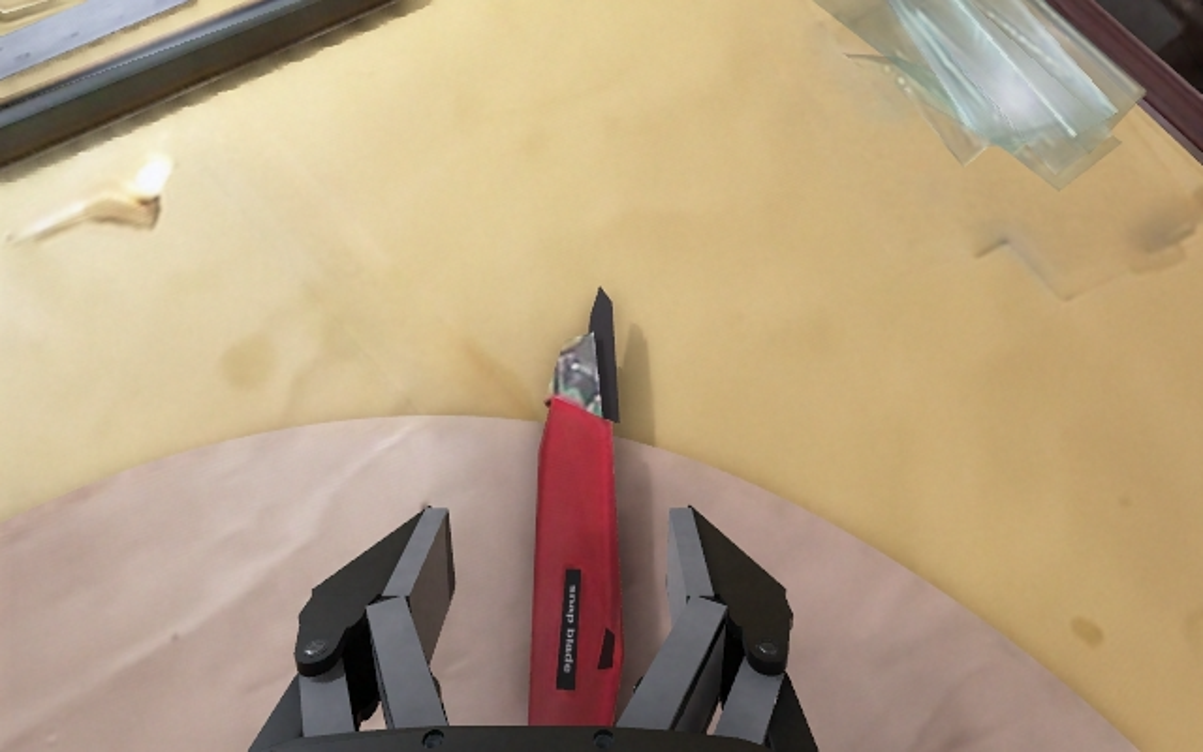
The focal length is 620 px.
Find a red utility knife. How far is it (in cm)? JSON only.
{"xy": [576, 519], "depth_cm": 22.5}
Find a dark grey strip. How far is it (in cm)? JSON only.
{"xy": [89, 111], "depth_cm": 29.4}
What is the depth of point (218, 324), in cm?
27.0
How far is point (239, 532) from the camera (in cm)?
23.7
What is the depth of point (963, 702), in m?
0.218
